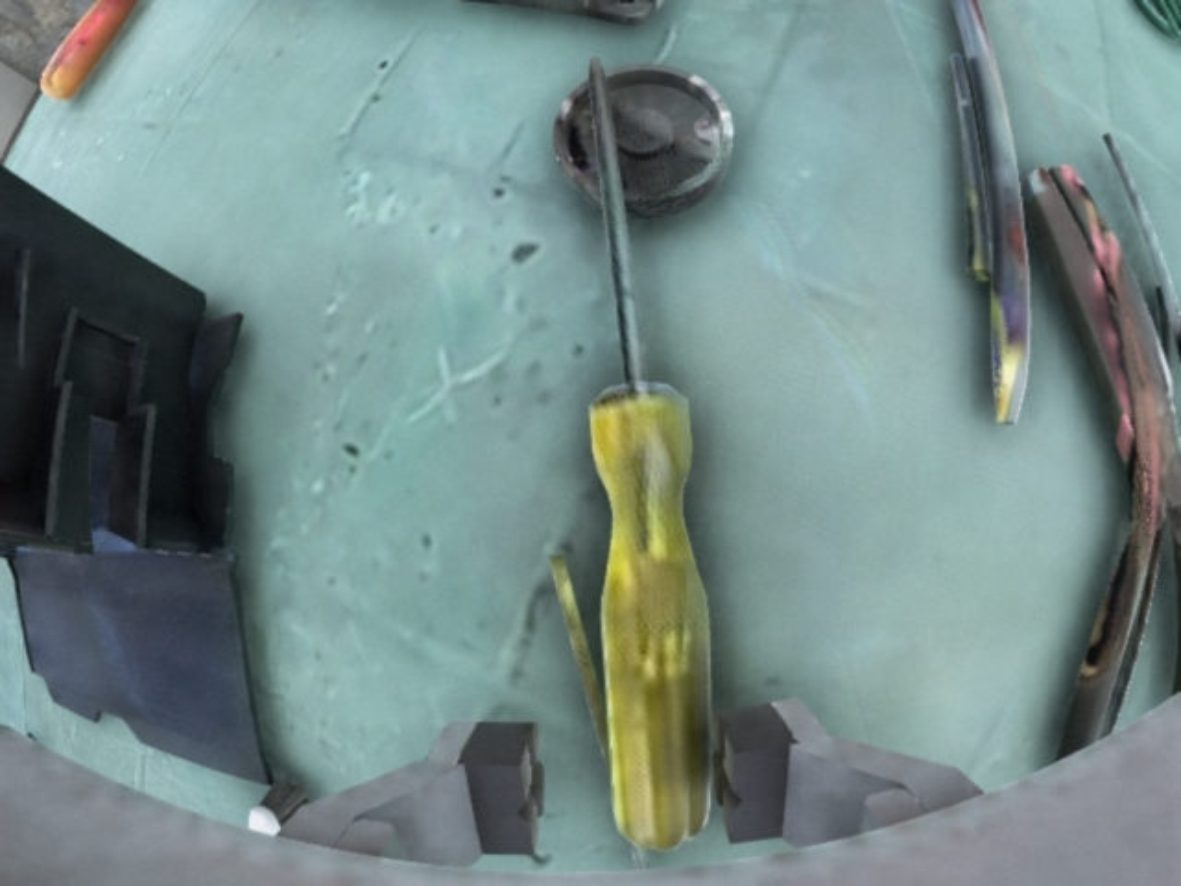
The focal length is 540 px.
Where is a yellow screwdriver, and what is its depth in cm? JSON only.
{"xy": [644, 683], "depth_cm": 8.0}
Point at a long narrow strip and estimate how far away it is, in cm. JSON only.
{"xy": [1008, 307], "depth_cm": 8.4}
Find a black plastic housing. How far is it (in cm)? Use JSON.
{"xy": [78, 381], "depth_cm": 8.0}
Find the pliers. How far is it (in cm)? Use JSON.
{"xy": [1154, 475], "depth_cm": 7.2}
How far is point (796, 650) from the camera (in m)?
0.09
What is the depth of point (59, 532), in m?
0.07
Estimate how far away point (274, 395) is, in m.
0.12
